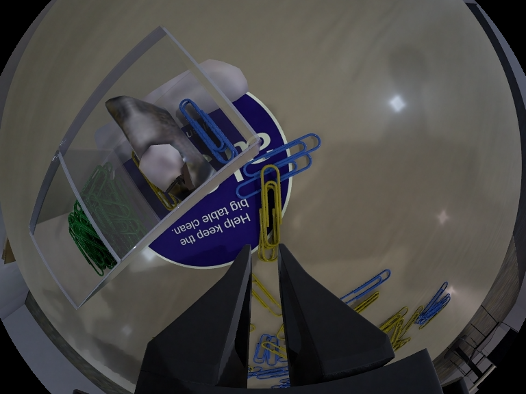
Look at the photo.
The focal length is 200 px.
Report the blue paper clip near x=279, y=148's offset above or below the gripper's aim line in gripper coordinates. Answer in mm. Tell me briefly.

It's 48 mm up.

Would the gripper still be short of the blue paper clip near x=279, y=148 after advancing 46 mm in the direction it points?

no

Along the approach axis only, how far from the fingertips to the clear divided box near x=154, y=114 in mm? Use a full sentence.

Along the tool axis, the clear divided box sits beyond the tool tip by 18 mm.

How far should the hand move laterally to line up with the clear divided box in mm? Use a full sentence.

Compared with the fingertips, the clear divided box sits off to the side by 56 mm left.

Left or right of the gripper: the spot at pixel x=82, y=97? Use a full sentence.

With respect to the fingers, the spot at pixel x=82, y=97 is located on the left.

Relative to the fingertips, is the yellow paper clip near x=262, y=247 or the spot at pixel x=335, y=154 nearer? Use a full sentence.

Comparing distances from the fingertips to the yellow paper clip near x=262, y=247 and to the spot at pixel x=335, y=154, the shorter one belongs to the yellow paper clip near x=262, y=247.

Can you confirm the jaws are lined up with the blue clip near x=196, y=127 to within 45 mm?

no

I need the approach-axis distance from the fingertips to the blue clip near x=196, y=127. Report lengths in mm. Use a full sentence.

Along the gripper's pointing direction, the blue clip near x=196, y=127 lies ahead of the fingertips by 37 mm.

